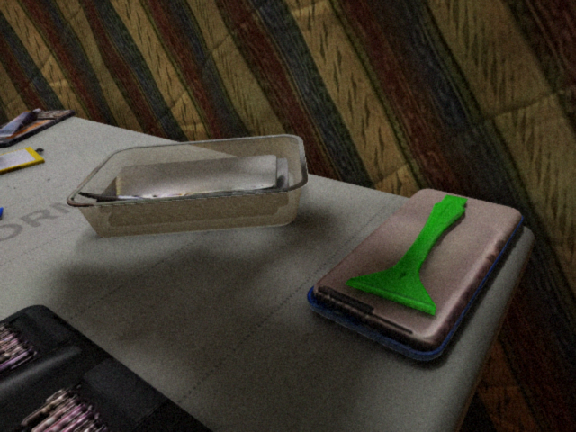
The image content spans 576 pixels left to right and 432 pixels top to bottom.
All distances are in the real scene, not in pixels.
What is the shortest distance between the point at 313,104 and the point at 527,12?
18.2 centimetres

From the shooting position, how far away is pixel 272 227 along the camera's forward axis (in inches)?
12.28

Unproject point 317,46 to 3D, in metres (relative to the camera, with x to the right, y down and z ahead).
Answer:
(0.026, -0.151, 0.372)

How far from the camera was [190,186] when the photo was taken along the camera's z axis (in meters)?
0.323

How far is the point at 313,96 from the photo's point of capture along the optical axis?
0.390 metres

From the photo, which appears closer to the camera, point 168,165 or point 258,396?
point 258,396

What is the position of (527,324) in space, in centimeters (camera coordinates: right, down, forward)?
(18.2, 8.2, 31.6)

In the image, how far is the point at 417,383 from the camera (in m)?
0.185

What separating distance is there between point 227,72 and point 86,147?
0.204m

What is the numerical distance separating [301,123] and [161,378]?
11.00 inches

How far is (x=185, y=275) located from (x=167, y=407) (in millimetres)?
98

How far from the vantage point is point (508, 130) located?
0.292 metres

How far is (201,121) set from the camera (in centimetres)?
50.8

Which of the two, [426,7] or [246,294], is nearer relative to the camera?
[246,294]

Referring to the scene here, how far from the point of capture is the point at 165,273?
10.69 inches

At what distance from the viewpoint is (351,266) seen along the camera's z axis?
24.0 centimetres

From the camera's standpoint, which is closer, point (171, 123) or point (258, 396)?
point (258, 396)

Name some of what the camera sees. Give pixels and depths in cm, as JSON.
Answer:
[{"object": "silver glue tube", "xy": [30, 114], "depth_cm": 60.3}]
